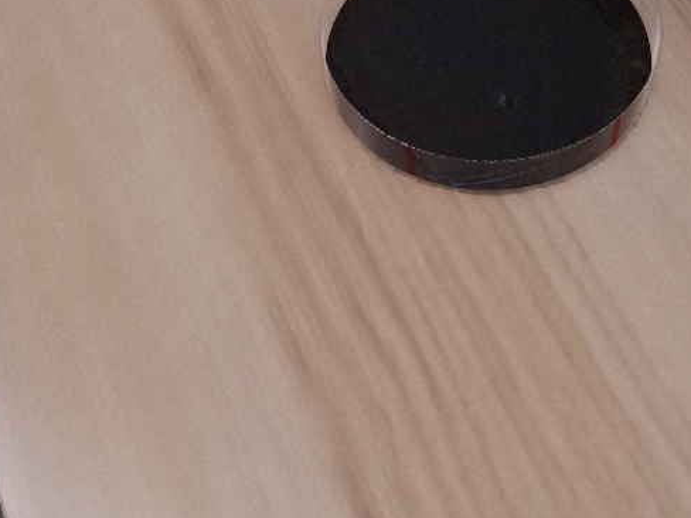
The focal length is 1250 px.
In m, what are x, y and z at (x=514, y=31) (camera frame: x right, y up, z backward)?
(0.045, 0.060, -0.330)

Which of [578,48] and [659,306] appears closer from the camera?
[659,306]

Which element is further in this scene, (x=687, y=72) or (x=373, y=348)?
(x=687, y=72)

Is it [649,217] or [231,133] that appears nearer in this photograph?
[649,217]

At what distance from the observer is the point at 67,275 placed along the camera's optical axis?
30.4cm

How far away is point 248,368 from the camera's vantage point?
0.289 meters

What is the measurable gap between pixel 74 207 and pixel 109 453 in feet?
0.223

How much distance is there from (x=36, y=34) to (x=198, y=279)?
93mm

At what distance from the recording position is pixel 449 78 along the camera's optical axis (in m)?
0.324

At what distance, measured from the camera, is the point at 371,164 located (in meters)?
0.315

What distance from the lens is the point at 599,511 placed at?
0.267m

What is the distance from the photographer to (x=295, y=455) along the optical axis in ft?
0.910

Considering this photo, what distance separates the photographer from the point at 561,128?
1.031 ft

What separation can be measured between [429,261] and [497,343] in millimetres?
27

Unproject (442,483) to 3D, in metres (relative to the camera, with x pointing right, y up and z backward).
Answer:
(0.021, -0.049, -0.272)

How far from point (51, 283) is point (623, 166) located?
0.144m

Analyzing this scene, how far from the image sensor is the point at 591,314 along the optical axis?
0.290 m

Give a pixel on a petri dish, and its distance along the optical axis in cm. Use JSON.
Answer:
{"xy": [465, 89], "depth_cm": 32.2}
